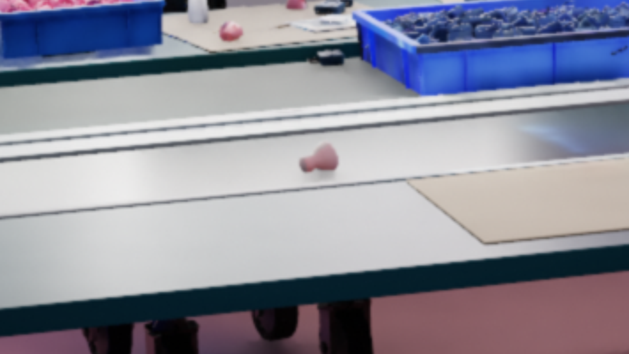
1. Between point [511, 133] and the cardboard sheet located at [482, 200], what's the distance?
Approx. 0.44 m
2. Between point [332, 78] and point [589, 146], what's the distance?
Approx. 0.63 m
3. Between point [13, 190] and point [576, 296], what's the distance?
Approx. 2.26 m
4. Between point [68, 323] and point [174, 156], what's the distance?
Approx. 0.75 m
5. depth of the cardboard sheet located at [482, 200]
Approx. 3.42 m
